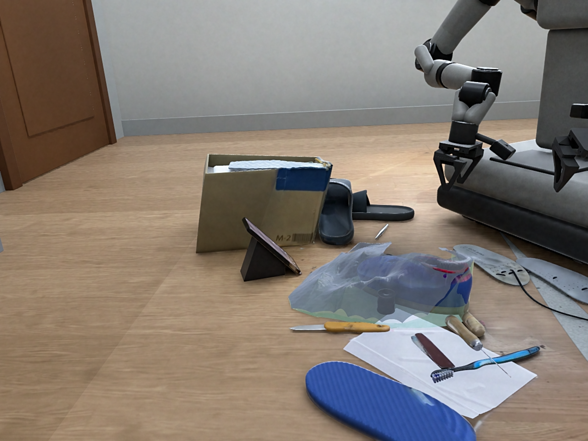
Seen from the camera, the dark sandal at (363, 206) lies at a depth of 139 cm.
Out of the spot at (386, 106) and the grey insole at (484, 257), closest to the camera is the grey insole at (484, 257).
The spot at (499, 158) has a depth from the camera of 120 cm.
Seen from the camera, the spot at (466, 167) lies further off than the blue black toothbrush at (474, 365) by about 49 cm.
